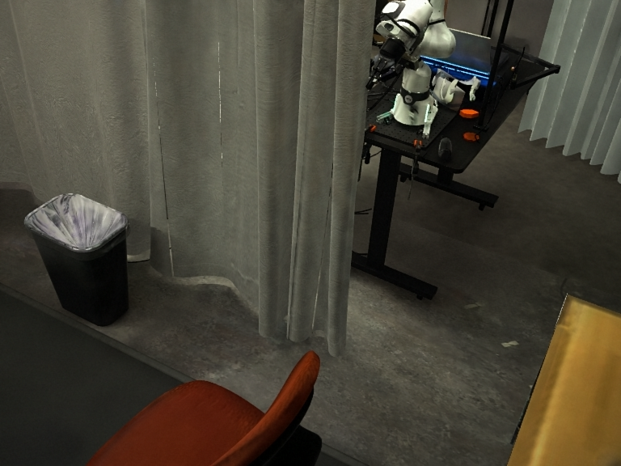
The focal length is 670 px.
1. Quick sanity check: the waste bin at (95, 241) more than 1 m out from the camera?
Yes
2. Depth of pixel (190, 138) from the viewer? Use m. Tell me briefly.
2.75 m from the camera.
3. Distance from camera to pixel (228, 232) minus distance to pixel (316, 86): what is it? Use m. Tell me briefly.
Roughly 0.86 m.
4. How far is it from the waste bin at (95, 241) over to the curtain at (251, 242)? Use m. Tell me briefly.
approx 0.69 m
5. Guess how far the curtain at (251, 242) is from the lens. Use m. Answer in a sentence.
Its depth is about 2.91 m.
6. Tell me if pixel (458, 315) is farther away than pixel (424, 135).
Yes
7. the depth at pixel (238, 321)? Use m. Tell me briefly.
3.07 m from the camera.
